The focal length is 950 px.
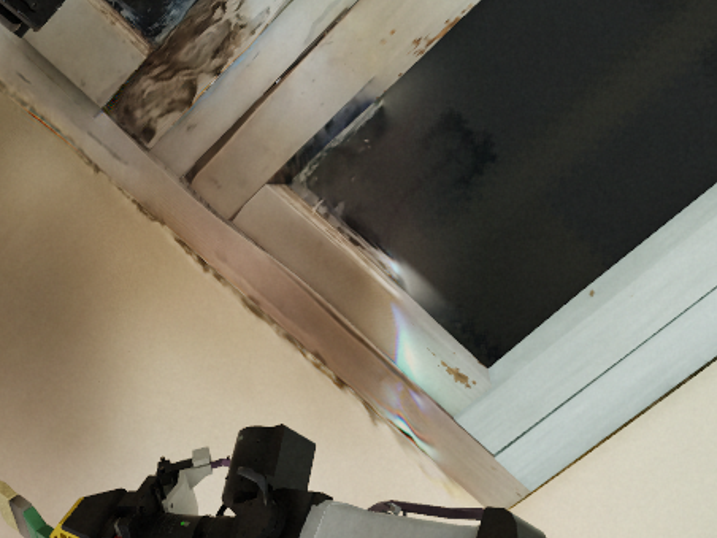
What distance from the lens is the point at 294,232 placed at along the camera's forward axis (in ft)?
2.940

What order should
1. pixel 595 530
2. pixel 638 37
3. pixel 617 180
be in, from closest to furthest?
pixel 638 37, pixel 617 180, pixel 595 530

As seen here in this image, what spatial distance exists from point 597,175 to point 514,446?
295 millimetres

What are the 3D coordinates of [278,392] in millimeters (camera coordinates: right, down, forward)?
(-81, 124, 966)

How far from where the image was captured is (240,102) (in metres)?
0.846

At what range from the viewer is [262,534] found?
69.4 cm

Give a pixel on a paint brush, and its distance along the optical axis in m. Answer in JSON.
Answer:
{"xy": [38, 529], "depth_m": 0.843}

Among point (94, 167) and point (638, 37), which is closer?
point (638, 37)

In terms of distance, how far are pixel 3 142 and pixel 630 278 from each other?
1.963 feet

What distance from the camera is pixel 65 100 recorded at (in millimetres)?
856

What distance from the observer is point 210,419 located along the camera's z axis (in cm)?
98.6

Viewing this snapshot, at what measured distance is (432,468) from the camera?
3.268 ft

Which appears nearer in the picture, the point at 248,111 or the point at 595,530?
the point at 248,111

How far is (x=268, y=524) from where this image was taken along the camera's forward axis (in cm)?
69.4

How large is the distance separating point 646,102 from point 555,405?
31.3cm

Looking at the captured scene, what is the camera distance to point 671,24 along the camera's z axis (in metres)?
0.808

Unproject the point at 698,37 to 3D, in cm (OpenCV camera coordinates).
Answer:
(29.0, -19.8, 81.1)

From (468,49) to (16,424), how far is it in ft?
1.997
